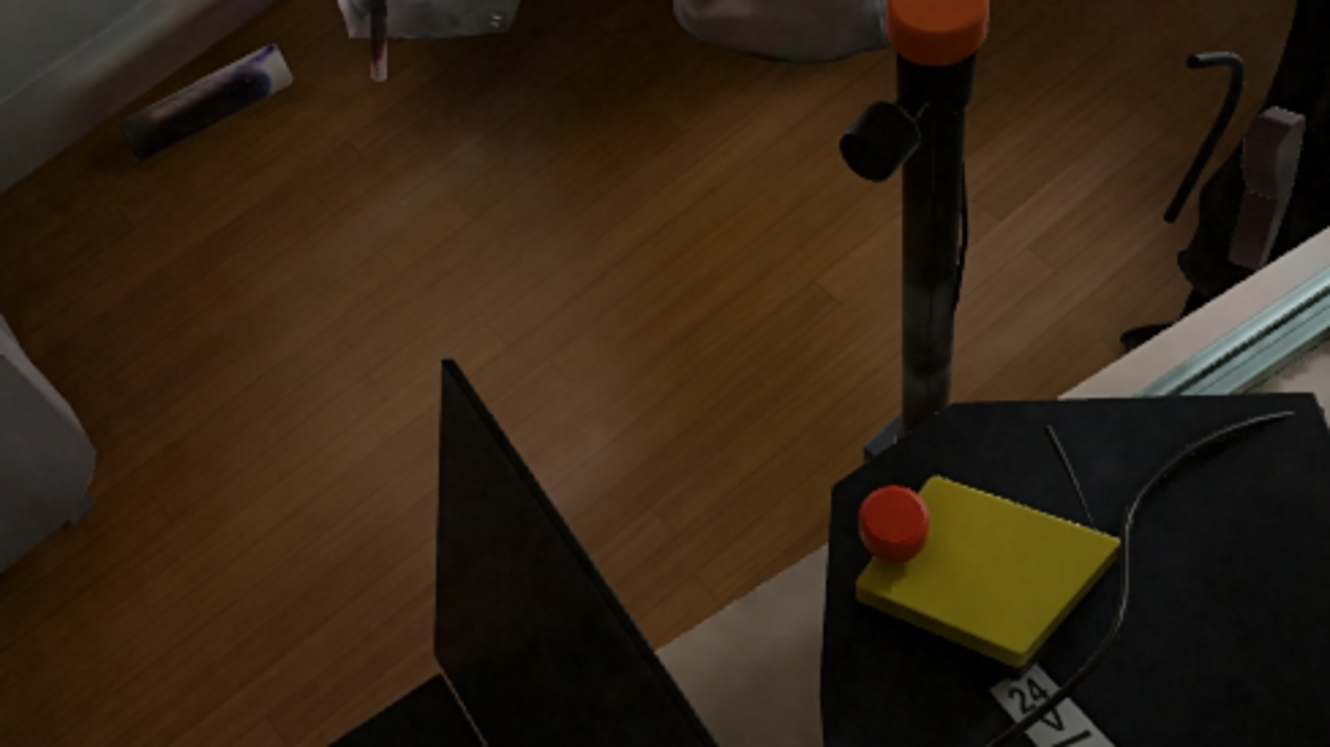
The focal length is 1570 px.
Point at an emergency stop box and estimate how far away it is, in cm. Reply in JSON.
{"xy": [947, 565], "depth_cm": 89.4}
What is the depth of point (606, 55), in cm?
238.3
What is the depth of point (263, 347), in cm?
221.6
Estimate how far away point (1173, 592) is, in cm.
90.6
